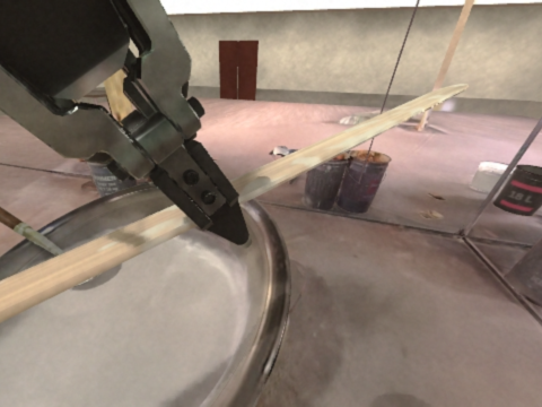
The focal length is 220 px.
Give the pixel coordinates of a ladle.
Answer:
[34,236]

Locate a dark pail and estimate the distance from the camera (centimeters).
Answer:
[348,195], 189.9 centimeters

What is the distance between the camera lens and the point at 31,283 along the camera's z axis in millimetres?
68

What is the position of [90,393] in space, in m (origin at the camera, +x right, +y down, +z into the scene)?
(-0.232, 0.245, 0.249)

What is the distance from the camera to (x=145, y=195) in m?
0.502

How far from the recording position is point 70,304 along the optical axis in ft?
1.106

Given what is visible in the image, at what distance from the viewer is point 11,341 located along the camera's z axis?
28.0 cm

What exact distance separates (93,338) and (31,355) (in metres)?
0.081

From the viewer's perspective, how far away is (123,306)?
346 mm

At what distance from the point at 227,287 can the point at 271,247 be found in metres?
0.137

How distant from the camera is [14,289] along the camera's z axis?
0.066 meters

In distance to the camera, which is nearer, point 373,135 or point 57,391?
point 373,135

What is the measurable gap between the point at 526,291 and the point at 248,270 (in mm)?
1683

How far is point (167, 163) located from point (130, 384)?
356 millimetres

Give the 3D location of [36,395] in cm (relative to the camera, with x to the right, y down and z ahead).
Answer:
(-30.1, 24.6, 23.9)

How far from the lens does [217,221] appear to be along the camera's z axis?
0.297ft

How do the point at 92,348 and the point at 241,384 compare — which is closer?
the point at 241,384

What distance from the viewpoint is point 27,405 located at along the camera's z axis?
0.231m
